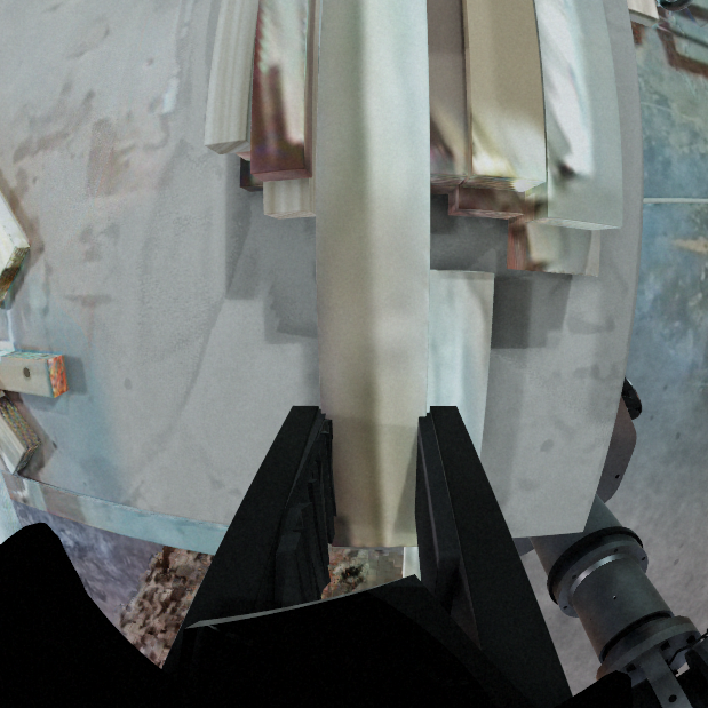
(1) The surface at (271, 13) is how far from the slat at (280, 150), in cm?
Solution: Looks like 6 centimeters.
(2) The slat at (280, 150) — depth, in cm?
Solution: Roughly 13 centimeters from the viewpoint.
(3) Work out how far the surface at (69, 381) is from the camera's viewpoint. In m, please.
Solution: Around 0.24 meters.
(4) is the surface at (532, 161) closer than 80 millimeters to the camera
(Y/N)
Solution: N.
